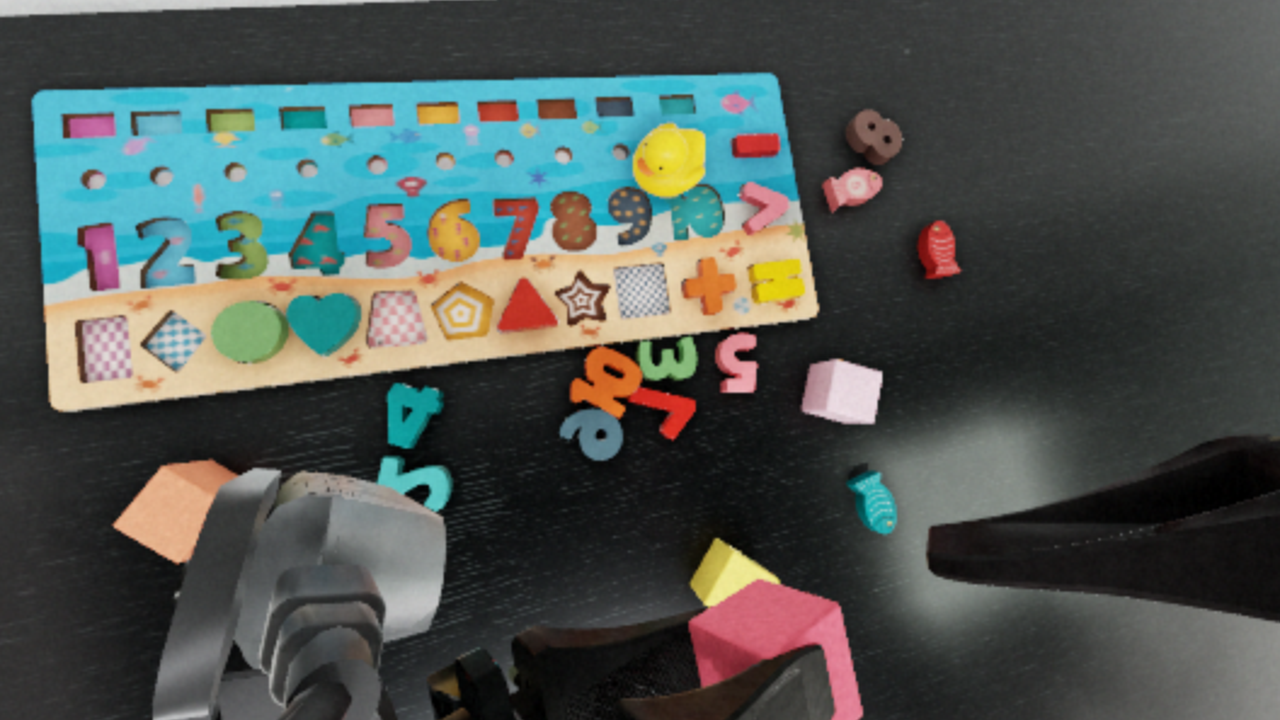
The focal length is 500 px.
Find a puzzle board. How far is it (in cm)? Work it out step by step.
Pixel: (275, 175)
Opposite edges: (417, 82), (434, 365)
Size in the image = √((434 - 417)² + (365 - 82)²) = 284 px
Actual size ≈ 17.9 cm
Depth = focal length × actual size / size in the image = 500 × 17.9 / 284 = 31.5 cm
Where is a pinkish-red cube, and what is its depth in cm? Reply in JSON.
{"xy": [760, 619], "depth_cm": 15.3}
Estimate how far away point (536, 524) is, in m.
0.303
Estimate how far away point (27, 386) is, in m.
0.265
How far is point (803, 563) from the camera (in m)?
0.330
